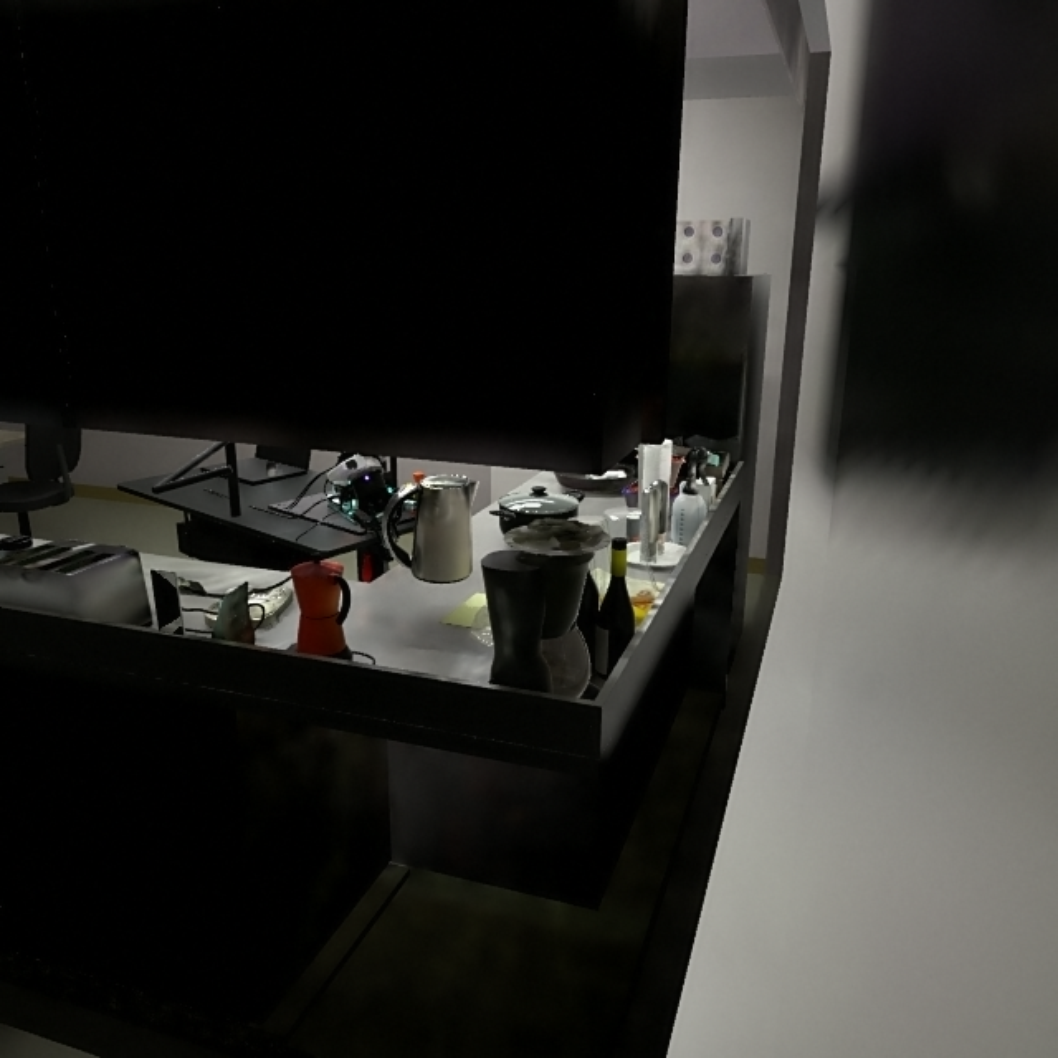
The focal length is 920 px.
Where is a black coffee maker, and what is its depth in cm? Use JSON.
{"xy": [533, 582], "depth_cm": 156.3}
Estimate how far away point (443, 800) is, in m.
2.47
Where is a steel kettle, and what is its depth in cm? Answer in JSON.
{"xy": [440, 511], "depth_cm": 208.8}
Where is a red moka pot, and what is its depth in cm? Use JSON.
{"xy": [328, 584], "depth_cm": 180.4}
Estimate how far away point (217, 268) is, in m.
1.56
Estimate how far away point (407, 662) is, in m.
1.93
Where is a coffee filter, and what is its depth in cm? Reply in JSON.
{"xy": [544, 531], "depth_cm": 162.6}
